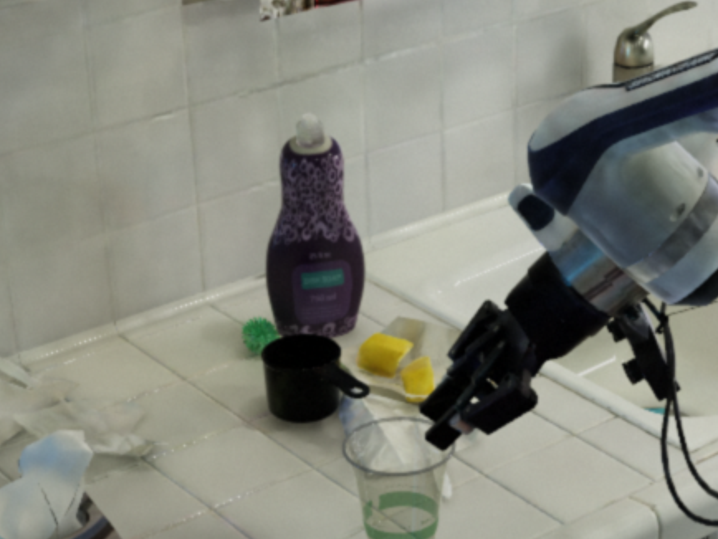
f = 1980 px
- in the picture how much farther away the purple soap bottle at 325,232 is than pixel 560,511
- 0.9 feet
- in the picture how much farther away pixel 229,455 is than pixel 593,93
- 1.5 feet
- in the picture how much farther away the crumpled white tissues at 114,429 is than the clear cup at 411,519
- 0.9 feet
